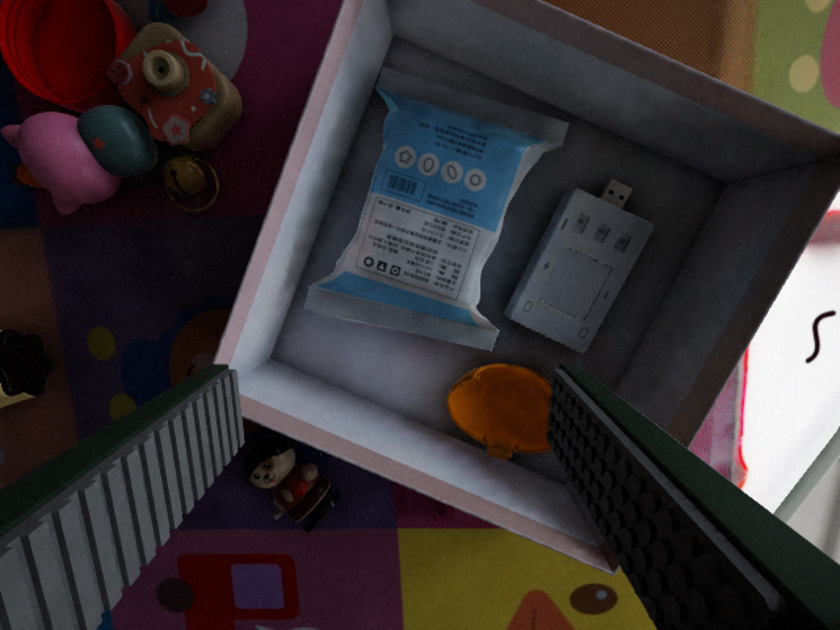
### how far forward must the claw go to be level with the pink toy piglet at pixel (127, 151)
4.1 inches in the pointing direction.

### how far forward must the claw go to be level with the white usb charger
3.5 inches in the pointing direction.

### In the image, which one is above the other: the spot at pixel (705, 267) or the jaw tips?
The spot at pixel (705, 267) appears above the jaw tips in the image.

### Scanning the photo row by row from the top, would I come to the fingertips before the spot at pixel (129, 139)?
No.

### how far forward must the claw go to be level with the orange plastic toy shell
3.9 inches in the pointing direction.

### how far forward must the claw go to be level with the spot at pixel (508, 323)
4.2 inches in the pointing direction.

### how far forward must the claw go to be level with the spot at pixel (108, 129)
3.9 inches in the pointing direction.

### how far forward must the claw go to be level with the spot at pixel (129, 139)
4.1 inches in the pointing direction.

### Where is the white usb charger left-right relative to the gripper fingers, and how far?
3.7 inches to the right, roughly.

